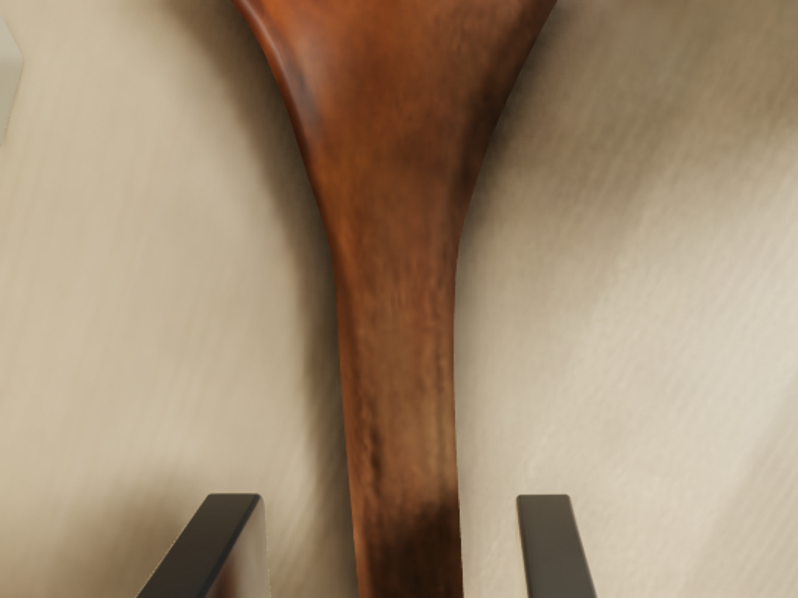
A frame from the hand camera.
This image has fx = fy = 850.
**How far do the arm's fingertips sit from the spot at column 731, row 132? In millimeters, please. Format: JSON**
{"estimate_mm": 77}

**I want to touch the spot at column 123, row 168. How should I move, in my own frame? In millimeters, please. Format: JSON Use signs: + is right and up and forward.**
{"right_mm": -41, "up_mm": 51, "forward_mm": 23}

